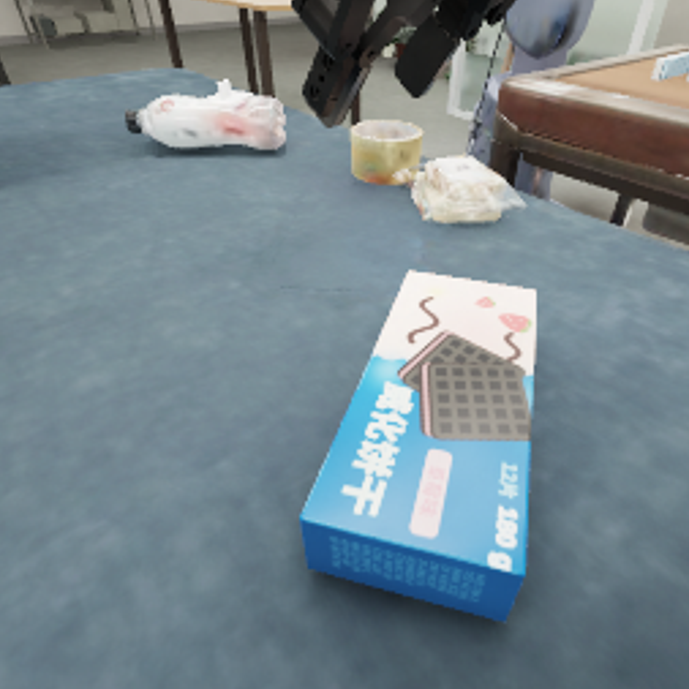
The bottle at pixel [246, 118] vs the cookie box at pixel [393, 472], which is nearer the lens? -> cookie box
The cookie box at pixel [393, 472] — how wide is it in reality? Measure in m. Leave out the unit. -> 0.094
